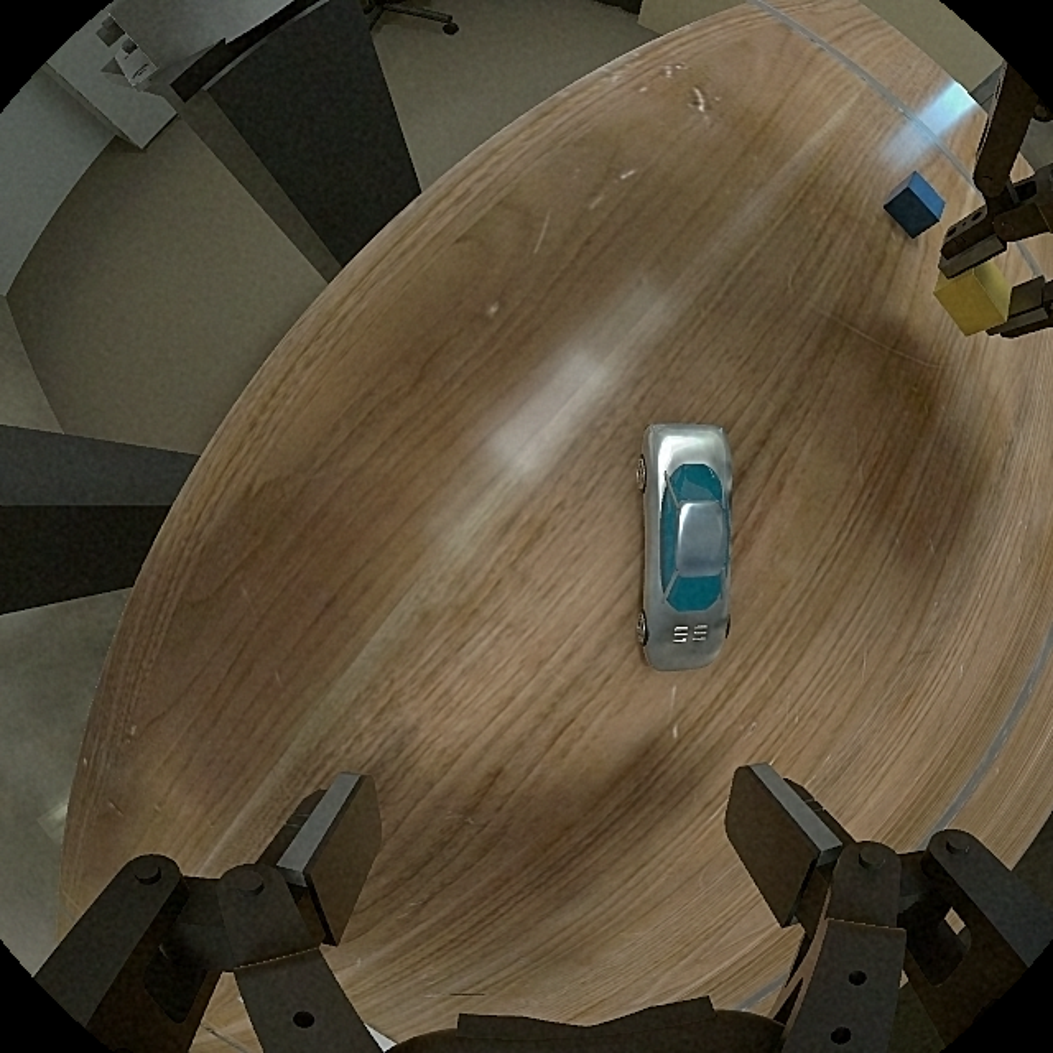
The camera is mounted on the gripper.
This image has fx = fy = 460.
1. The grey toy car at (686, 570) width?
1.1 in
